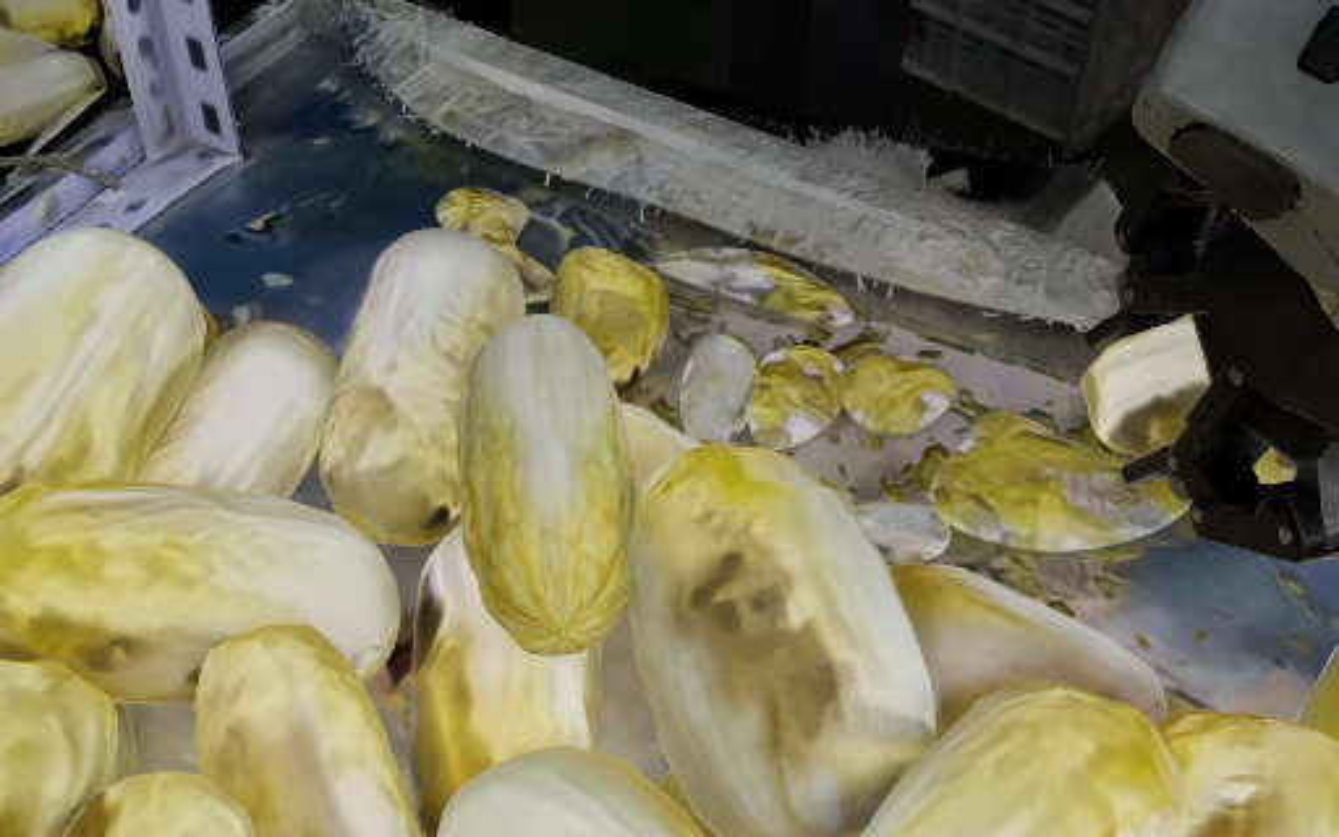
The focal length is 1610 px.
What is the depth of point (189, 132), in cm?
84.5
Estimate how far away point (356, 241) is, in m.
0.795
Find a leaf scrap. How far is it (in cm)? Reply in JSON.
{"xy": [1031, 477], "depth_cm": 68.7}
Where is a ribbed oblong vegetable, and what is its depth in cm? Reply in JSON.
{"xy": [563, 398], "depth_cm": 55.9}
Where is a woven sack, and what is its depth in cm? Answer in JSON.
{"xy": [1002, 234], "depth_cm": 76.5}
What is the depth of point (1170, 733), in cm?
50.7
